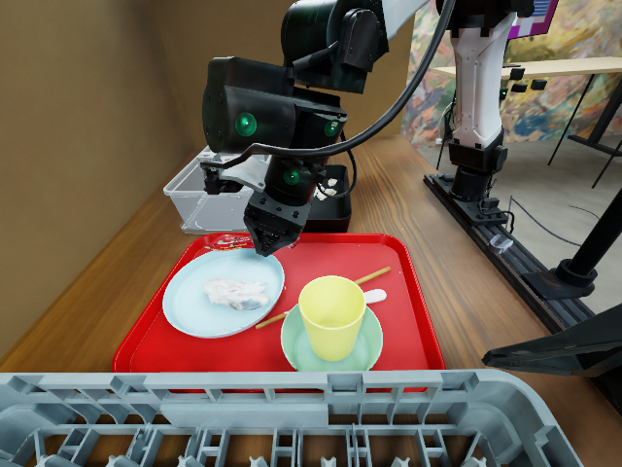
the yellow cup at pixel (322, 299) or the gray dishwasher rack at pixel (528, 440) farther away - The yellow cup.
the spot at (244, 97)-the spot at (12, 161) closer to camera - The spot at (244, 97).
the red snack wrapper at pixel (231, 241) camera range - 39.4 cm.
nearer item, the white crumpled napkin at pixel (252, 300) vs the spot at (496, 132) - The white crumpled napkin at pixel (252, 300).
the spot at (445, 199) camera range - 61.8 cm.
